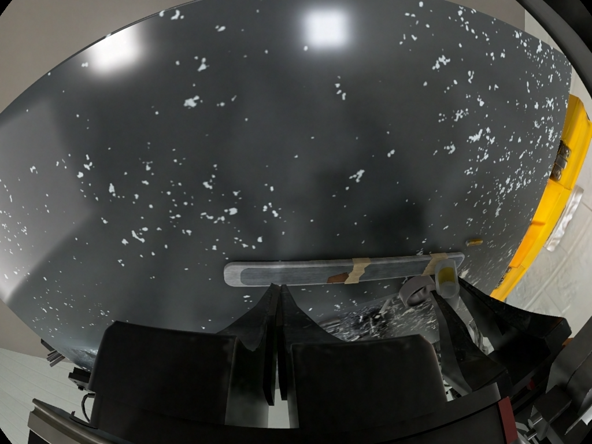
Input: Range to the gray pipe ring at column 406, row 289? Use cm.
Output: 19.0
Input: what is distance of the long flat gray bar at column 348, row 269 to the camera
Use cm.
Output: 15.9
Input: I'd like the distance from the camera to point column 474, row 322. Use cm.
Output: 37.9
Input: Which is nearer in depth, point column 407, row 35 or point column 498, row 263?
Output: point column 407, row 35
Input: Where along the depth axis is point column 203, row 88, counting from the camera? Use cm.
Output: 8.7
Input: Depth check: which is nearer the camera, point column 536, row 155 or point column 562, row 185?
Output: point column 536, row 155
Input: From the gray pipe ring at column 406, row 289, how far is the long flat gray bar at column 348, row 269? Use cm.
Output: 7.0
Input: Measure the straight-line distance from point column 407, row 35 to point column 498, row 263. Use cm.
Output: 27.4
